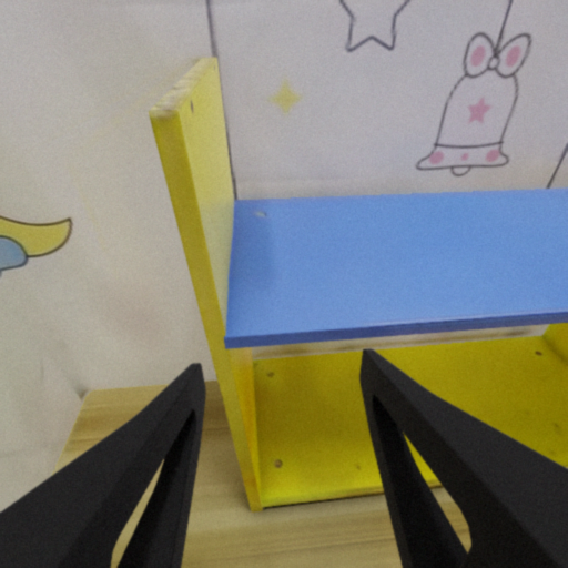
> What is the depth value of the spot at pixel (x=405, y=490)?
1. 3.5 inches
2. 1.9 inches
1
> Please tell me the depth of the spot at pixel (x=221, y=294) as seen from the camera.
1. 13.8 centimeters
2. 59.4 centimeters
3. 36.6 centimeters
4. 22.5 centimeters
4
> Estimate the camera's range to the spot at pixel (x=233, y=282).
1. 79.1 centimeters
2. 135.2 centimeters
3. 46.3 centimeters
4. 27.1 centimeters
4
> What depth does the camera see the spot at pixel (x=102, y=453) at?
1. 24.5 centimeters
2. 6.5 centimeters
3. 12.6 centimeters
2
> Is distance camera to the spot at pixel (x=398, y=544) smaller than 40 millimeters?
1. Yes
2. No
2
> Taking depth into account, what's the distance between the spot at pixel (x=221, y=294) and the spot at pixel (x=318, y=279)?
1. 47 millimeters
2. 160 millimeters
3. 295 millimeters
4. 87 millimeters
4
